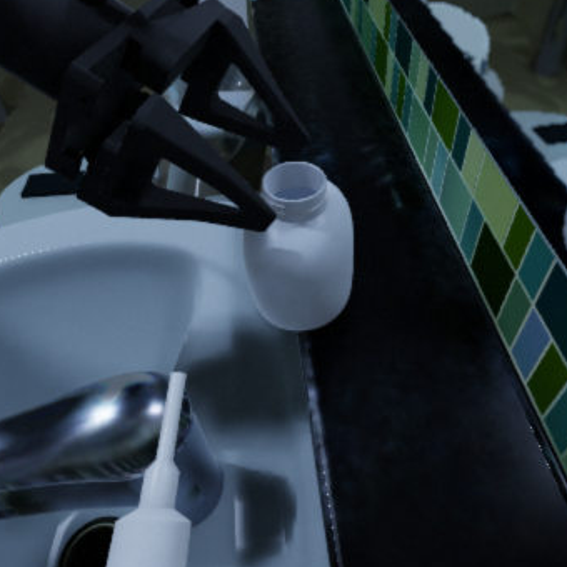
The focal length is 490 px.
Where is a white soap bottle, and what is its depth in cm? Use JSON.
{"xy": [312, 217], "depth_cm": 26.3}
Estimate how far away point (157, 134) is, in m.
0.19
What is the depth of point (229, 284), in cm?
44.3
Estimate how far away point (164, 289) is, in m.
0.49
